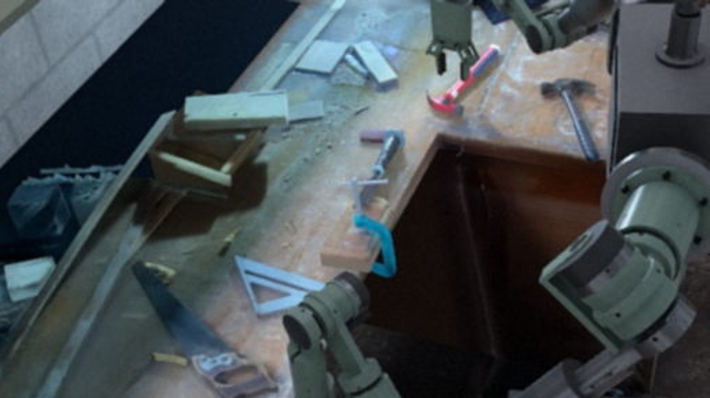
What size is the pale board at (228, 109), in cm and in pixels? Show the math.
True span ≈ 22.9 cm
Edge pixels: (185, 112), (288, 107)
Apparent span = √((288 − 185)² + (112 − 107)²) = 103 px
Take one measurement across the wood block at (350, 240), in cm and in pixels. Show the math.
True span ≈ 10.8 cm
Edge pixels: (332, 230), (377, 256)
Apparent span = √((377 − 332)² + (256 − 230)²) = 52 px
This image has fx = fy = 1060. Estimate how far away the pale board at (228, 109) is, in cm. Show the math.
Distance from the camera = focal length × true span / apparent span = 1060 × 22.9 / 103 = 235.7 cm
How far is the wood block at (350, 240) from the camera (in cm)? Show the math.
Distance from the camera = focal length × true span / apparent span = 1060 × 10.8 / 52 = 220.2 cm
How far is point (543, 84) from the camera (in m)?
2.483
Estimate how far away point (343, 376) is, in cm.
135.3
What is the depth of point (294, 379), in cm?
136.4
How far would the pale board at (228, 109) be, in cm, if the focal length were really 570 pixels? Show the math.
Distance from the camera = focal length × true span / apparent span = 570 × 22.9 / 103 = 126.7 cm
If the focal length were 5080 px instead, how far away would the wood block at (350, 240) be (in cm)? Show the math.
Distance from the camera = focal length × true span / apparent span = 5080 × 10.8 / 52 = 1055.1 cm
